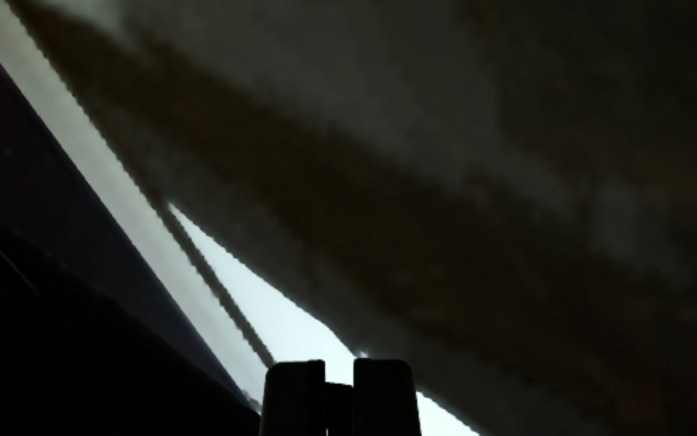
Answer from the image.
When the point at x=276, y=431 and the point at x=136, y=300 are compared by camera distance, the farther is the point at x=136, y=300.
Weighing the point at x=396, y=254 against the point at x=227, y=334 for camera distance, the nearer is the point at x=396, y=254.
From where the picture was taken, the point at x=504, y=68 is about thirteen centimetres away.
